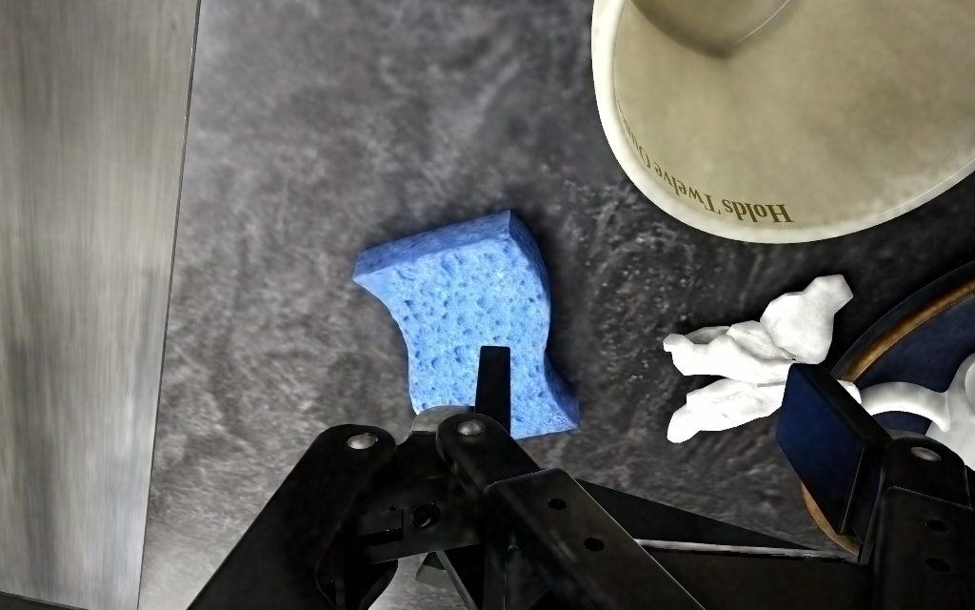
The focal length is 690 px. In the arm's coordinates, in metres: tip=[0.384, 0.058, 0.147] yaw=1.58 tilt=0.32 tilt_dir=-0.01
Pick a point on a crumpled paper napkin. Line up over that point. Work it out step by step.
Crumpled paper napkin: at (725, 354)
Spot straight below the gripper: (605, 152)
Offset right in the image ≈ 0.060 m
Offset up in the image ≈ -0.081 m
Image right, in the arm's axes = (cos(yaw), sin(yaw)) = (cos(1.58), sin(1.58)) = (-0.009, 1.000)
Image up, in the arm's axes = (-sin(yaw), cos(yaw)) = (-1.000, -0.009)
Move = offset right * image right + offset up * image up = 0.060 * (-0.009, 1.000) + (-0.081) * (-1.000, -0.009) = (0.080, 0.061) m
Goal = tip + move = (0.384, 0.058) + (0.080, 0.061) = (0.464, 0.119) m
Length of the move = sqrt(0.080^2 + 0.061^2) = 0.101 m
Lined up already (within 0.02 m)? 0.101 >= 0.02, so no
